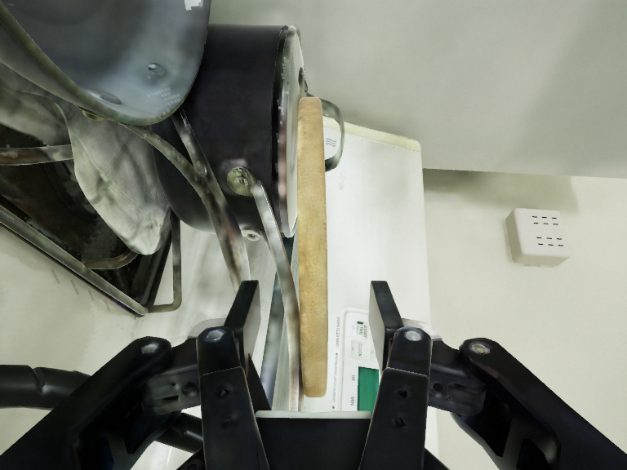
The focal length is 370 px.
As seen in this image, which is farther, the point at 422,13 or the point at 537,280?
the point at 537,280

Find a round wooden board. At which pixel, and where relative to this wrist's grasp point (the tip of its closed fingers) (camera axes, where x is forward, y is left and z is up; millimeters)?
(312, 164), offset (-7, 1, 58)

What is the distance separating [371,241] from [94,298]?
276mm

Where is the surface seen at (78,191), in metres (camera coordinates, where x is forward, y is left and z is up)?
(0.270, 0.169, 0.031)

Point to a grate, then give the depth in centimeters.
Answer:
(20, 227), 19.4 centimeters

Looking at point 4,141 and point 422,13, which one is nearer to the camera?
point 4,141

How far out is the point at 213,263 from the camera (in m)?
0.43

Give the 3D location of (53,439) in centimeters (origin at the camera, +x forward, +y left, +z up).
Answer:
(8.2, 5.7, -4.5)

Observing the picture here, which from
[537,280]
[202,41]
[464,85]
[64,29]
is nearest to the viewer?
[64,29]

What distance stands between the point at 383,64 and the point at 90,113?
0.38m

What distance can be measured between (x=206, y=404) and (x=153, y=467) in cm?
32.2

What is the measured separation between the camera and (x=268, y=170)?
0.24m

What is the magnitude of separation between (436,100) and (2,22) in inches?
18.96

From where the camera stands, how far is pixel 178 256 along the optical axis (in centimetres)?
31.7

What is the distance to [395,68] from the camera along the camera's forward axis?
0.46 m

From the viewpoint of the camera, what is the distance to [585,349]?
0.58m

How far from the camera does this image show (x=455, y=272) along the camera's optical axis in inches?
25.50

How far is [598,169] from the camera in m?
0.58

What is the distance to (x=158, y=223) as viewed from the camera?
26.7cm
